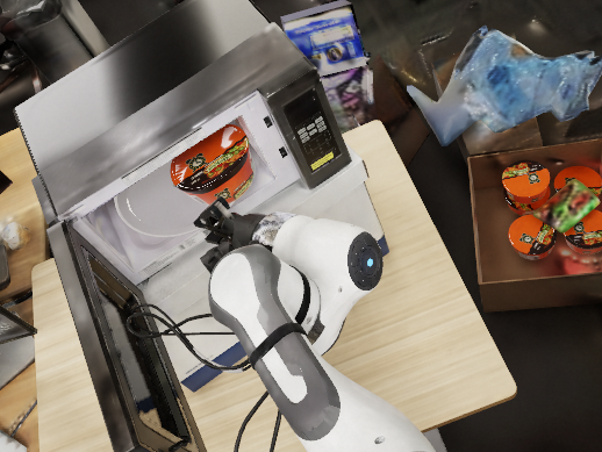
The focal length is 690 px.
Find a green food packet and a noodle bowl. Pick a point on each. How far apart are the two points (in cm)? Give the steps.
Green food packet: at (564, 210), depth ≈ 209.6 cm
Noodle bowl: at (585, 235), depth ≈ 205.6 cm
Gap across the image ≈ 8.4 cm
Depth gap = 209.6 − 205.6 = 4.0 cm
Straight-line distance = √(gap across the image² + depth gap²) = √(8.4² + 4.0²) = 9.3 cm
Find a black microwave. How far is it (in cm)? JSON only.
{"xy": [258, 69], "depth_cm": 102.0}
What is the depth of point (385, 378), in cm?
128.0
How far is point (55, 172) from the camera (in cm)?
103.0
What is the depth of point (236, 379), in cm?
137.5
